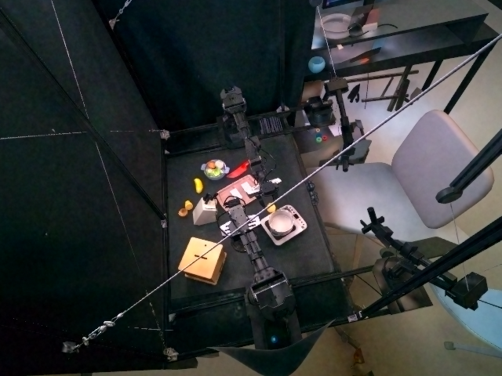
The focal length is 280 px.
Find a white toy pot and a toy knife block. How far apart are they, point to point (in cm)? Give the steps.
White toy pot: pixel (285, 220), depth ≈ 130.9 cm
Toy knife block: pixel (202, 217), depth ≈ 131.8 cm
Difference in the image plane ≈ 39.2 cm
Depth difference = 131.8 - 130.9 = 0.9 cm
Straight-line distance = √(difference in the image plane² + depth difference²) = √(39.2² + 0.9²) = 39.2 cm
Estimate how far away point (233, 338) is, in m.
1.103
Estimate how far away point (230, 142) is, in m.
1.610
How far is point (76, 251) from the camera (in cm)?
68.4
